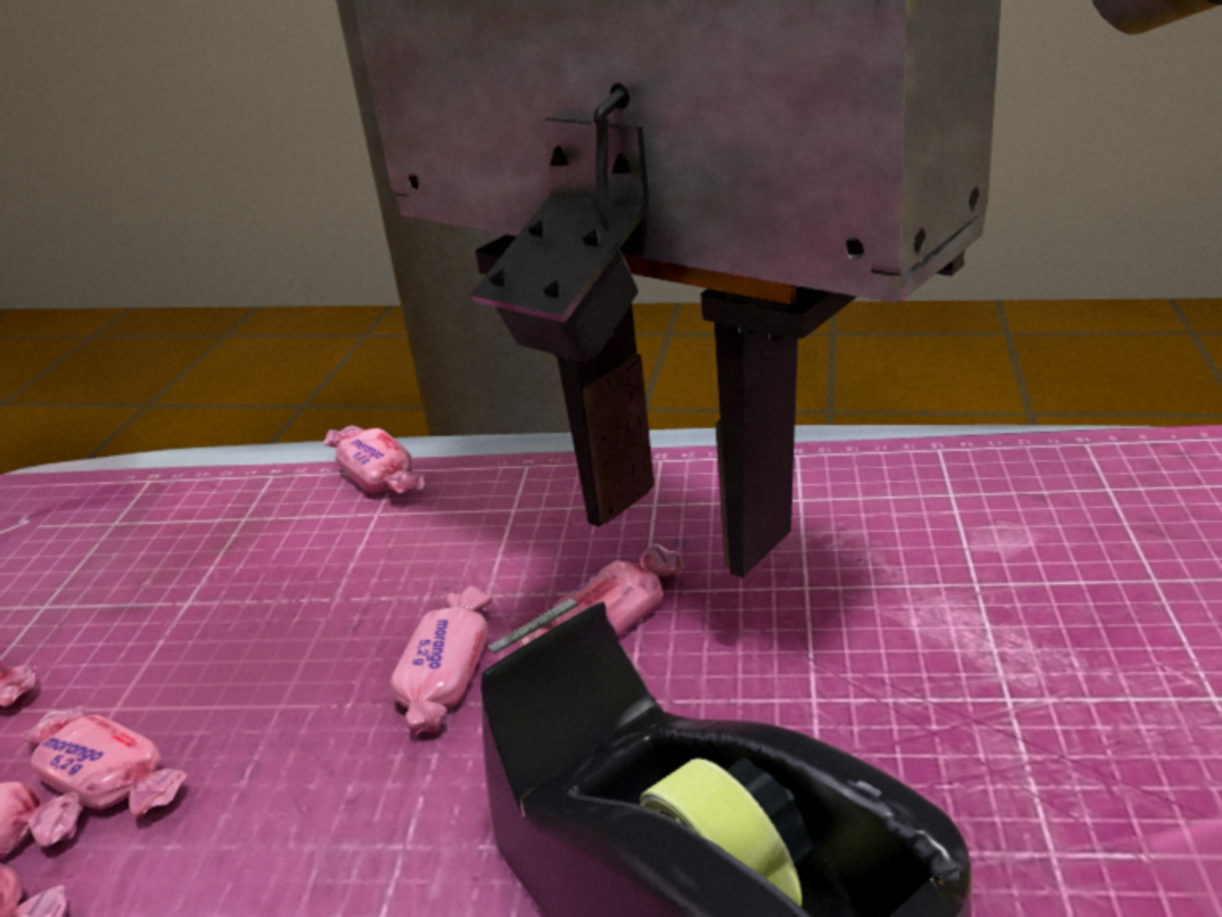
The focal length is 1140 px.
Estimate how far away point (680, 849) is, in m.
0.201
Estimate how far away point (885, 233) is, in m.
0.222
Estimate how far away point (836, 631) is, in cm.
33.2
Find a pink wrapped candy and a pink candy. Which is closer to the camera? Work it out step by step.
Pink wrapped candy: pixel (424, 664), depth: about 31.9 cm
Pink candy: pixel (381, 472), depth: about 41.9 cm
Comparison: 31.9 < 41.9
Answer: pink wrapped candy
